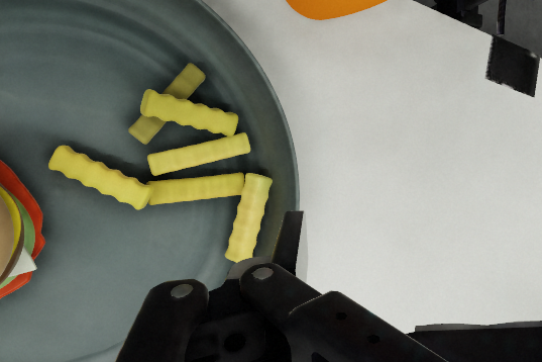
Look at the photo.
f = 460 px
the yellow toy fry at (172, 191) distance (gripper tips) (cm):
14.5
point (50, 180) separation from fingertips (cm):
19.3
